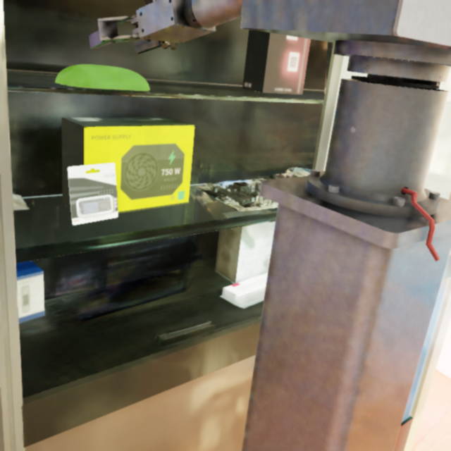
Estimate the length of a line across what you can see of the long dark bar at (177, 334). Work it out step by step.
True span ≈ 13.7 cm
Edges: (156, 341), (214, 324)
Span in the image = √((214 − 156)² + (341 − 324)²) = 60 px
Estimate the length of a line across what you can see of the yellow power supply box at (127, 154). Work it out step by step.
True span ≈ 19.5 cm
Edges: (127, 117), (128, 211)
Span in the image = √((128 − 127)² + (211 − 117)²) = 94 px
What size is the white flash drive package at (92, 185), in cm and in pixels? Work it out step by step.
True span ≈ 11.0 cm
Edges: (91, 164), (95, 221)
Span in the image = √((95 − 91)² + (221 − 164)²) = 57 px
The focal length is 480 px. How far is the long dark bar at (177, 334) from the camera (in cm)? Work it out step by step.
Depth = focal length × true span ÷ span in the image = 480 × 13.7 ÷ 60 = 109.6 cm
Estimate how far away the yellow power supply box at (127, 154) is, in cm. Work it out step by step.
Depth = focal length × true span ÷ span in the image = 480 × 19.5 ÷ 94 = 99.6 cm
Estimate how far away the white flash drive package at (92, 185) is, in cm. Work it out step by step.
Depth = focal length × true span ÷ span in the image = 480 × 11.0 ÷ 57 = 92.6 cm
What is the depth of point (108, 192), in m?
0.946
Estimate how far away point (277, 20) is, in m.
0.395
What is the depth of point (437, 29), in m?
0.343
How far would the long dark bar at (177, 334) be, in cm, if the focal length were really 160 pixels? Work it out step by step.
Depth = focal length × true span ÷ span in the image = 160 × 13.7 ÷ 60 = 36.5 cm
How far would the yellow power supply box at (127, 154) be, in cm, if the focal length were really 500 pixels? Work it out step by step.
Depth = focal length × true span ÷ span in the image = 500 × 19.5 ÷ 94 = 103.7 cm
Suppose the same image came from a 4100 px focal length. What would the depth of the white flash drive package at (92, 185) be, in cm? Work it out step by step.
Depth = focal length × true span ÷ span in the image = 4100 × 11.0 ÷ 57 = 791.2 cm
